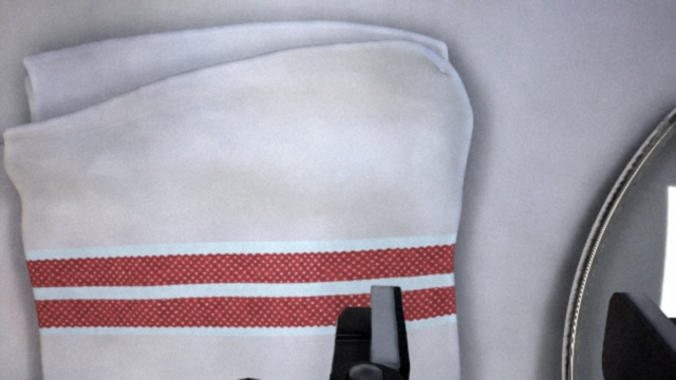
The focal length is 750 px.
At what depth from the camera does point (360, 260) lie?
0.250m

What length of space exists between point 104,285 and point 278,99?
86 millimetres

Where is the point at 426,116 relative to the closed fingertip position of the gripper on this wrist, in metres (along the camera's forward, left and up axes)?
(0.076, 0.008, 0.054)

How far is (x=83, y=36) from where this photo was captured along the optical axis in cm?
25.7

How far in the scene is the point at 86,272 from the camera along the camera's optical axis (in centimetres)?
25.4

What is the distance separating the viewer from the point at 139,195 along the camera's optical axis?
9.88 inches

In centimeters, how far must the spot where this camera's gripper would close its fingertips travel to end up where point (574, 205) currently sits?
10.2

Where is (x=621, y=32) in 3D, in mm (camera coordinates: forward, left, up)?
(251, -95, 53)

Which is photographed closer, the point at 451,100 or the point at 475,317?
the point at 451,100

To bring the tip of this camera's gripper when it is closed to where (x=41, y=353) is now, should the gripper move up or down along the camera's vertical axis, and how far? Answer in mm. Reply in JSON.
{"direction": "down", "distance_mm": 25}

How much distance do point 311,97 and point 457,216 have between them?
0.062 metres

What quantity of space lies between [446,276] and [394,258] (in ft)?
0.060

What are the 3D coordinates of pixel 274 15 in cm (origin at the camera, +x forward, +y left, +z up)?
(25.4, 2.2, 5.9)

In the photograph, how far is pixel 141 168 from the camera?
9.86 inches

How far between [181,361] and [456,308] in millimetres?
97

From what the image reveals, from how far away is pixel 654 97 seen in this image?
0.253m

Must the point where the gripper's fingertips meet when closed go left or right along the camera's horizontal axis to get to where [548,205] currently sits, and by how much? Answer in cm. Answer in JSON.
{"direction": "right", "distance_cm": 3.6}

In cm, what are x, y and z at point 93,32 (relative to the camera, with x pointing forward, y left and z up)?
(25.7, 8.4, 5.4)

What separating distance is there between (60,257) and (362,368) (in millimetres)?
165

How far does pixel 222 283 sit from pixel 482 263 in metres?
0.089

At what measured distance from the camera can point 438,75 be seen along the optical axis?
242 mm

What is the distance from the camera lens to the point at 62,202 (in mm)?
252

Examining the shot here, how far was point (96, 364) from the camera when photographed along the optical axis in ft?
0.844
